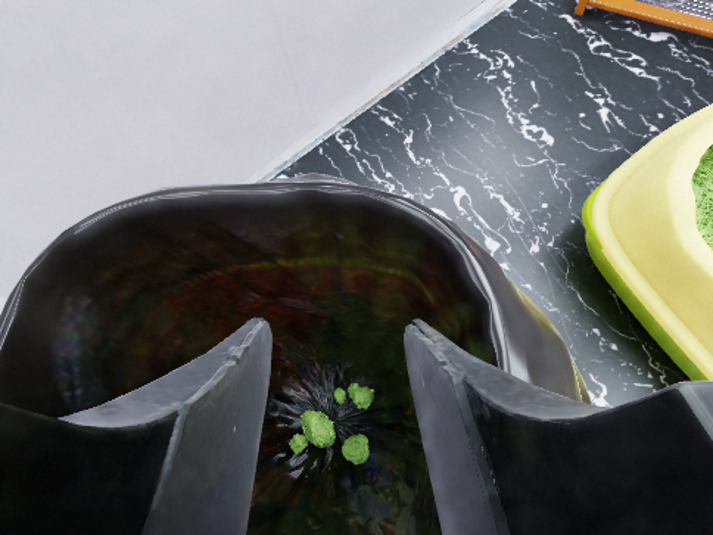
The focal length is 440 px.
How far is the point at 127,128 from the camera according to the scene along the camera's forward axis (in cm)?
41.8

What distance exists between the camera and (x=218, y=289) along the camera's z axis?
1.097 ft

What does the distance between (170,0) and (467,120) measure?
0.36 meters

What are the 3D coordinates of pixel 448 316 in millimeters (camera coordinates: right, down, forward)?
(53, 28, 251)

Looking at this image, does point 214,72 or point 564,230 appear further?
point 564,230

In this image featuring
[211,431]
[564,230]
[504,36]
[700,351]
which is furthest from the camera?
[504,36]

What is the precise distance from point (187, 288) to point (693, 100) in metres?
0.62

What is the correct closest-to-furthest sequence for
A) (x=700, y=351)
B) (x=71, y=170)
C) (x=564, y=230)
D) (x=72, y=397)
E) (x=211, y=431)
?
(x=211, y=431), (x=72, y=397), (x=700, y=351), (x=71, y=170), (x=564, y=230)

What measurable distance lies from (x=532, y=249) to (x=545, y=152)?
130 mm

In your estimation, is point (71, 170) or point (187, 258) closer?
point (187, 258)

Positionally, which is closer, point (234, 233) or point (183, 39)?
point (234, 233)

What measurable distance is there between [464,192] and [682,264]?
0.24 meters

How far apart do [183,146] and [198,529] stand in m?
0.46

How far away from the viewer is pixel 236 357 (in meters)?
0.10

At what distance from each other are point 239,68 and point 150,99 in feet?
0.30

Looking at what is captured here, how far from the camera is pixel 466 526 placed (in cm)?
9.2

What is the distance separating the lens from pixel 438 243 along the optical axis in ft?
0.70

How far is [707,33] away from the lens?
541 mm

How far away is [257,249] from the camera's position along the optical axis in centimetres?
28.3

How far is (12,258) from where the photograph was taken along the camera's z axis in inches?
17.70

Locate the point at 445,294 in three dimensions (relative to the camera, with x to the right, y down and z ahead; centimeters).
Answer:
(4.9, 1.5, 24.0)

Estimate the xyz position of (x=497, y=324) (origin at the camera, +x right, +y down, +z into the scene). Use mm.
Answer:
(61, 25, 189)

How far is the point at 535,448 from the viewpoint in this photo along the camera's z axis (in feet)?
0.20
